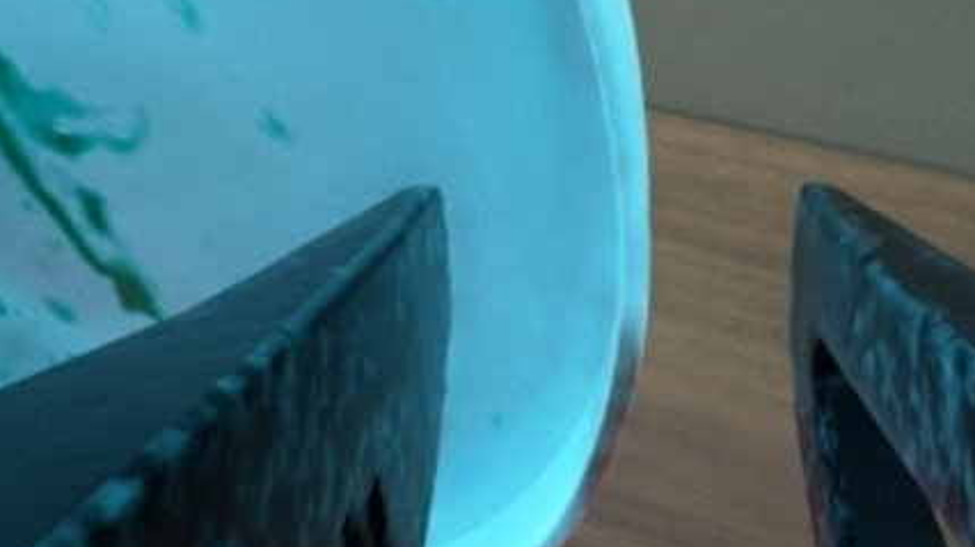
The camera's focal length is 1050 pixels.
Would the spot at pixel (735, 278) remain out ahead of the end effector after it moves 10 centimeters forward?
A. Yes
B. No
A
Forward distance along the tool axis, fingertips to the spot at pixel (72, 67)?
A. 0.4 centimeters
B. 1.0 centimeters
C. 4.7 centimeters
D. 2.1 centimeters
C
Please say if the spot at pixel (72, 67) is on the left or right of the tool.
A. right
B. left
B
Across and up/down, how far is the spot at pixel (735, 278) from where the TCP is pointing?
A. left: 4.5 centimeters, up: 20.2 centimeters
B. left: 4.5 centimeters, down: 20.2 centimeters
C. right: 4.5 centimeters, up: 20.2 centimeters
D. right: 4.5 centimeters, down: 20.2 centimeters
D
